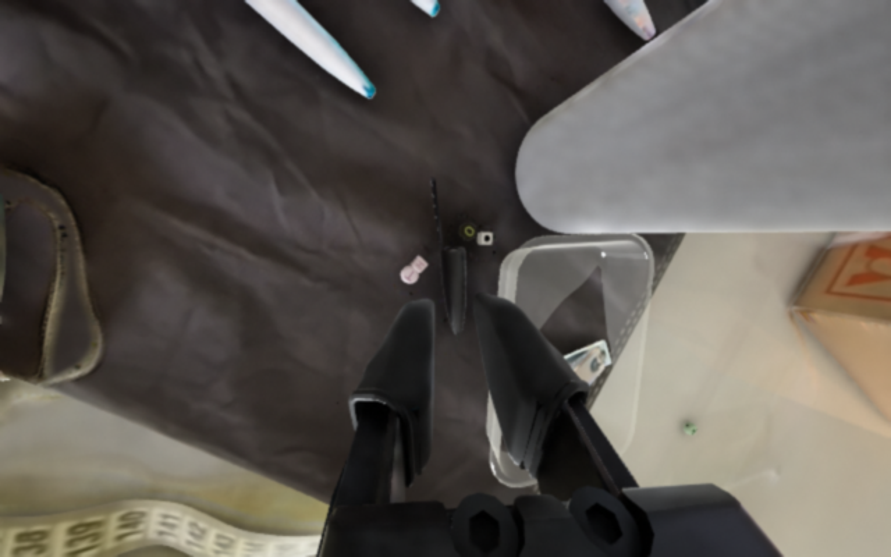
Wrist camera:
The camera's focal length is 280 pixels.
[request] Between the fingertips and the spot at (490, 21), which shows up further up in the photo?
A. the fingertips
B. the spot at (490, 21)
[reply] B.
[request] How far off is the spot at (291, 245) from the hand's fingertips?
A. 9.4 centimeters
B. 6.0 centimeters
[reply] B.
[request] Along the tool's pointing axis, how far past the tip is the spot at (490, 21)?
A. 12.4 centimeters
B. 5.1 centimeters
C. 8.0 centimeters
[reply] B.
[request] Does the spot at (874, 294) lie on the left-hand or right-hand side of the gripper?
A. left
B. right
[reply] B.
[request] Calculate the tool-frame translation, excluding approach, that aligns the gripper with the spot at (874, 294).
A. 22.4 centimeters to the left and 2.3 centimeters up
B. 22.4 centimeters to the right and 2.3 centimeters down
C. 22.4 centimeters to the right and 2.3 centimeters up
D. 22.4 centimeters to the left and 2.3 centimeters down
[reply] B.
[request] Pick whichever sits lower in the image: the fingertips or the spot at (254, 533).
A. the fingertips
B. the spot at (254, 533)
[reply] B.
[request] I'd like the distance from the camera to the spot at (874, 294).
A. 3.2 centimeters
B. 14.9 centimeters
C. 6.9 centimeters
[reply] B.
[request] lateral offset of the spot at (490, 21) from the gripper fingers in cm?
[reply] 1.7 centimeters to the right
